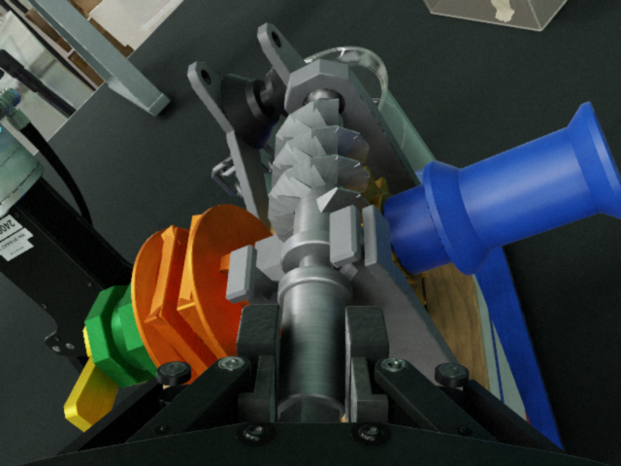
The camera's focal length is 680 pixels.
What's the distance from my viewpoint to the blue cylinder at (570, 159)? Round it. 17 centimeters
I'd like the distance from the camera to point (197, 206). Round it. 58 centimeters
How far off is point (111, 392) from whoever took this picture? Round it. 24 centimeters
